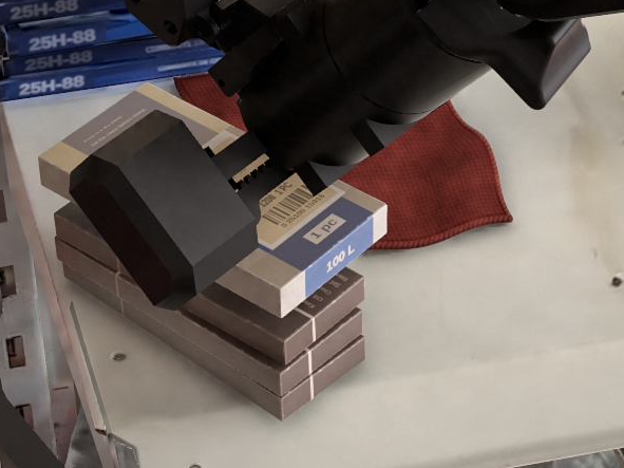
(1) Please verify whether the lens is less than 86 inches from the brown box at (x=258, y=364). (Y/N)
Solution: Y
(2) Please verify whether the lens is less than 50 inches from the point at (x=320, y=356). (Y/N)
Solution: Y
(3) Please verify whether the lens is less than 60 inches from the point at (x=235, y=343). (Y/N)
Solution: Y
